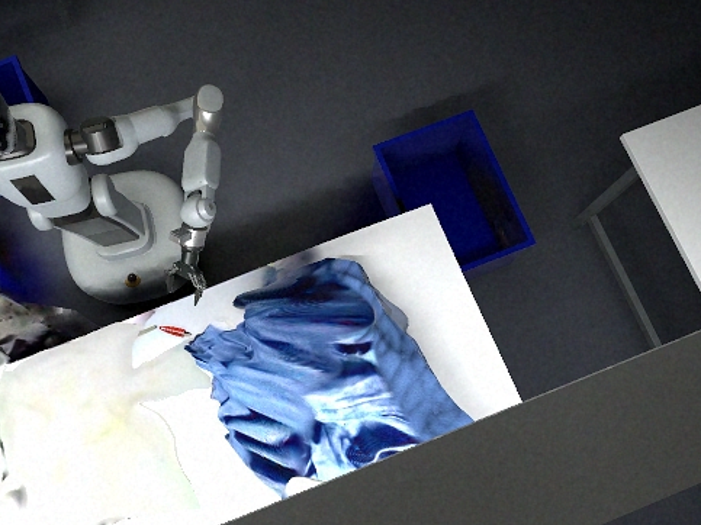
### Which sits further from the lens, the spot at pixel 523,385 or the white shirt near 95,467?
The spot at pixel 523,385, by depth.

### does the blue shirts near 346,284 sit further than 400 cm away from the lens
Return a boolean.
false

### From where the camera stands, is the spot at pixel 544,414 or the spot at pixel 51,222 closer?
Should be the spot at pixel 544,414.

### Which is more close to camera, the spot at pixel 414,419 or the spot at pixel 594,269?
Should be the spot at pixel 414,419.

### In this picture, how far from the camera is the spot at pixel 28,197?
Maybe 194 cm.

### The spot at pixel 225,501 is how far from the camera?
Close to 207 cm.

